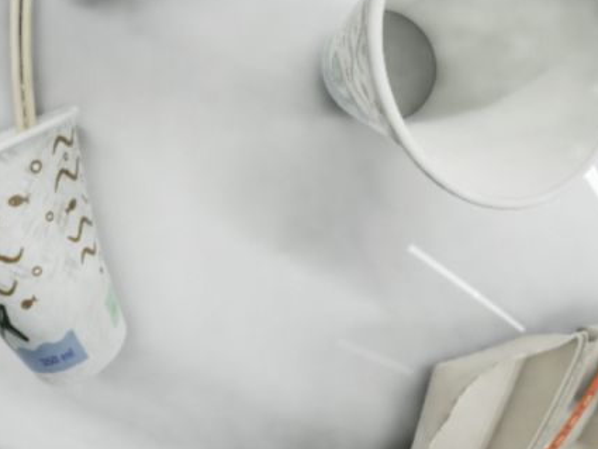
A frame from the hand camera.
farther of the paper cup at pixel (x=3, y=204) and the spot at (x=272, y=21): spot at (x=272, y=21)
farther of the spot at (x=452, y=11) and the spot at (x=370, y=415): spot at (x=370, y=415)
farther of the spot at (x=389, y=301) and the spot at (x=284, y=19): spot at (x=389, y=301)
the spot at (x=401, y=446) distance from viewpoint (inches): 11.6
